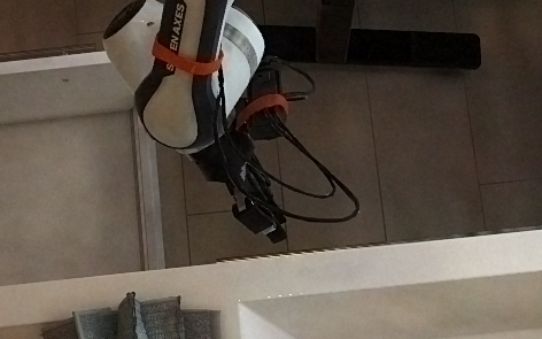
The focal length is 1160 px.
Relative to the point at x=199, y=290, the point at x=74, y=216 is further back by 0.30 m.
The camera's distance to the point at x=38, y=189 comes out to 1.72 m.
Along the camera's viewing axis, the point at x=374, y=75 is 2.41 m out.
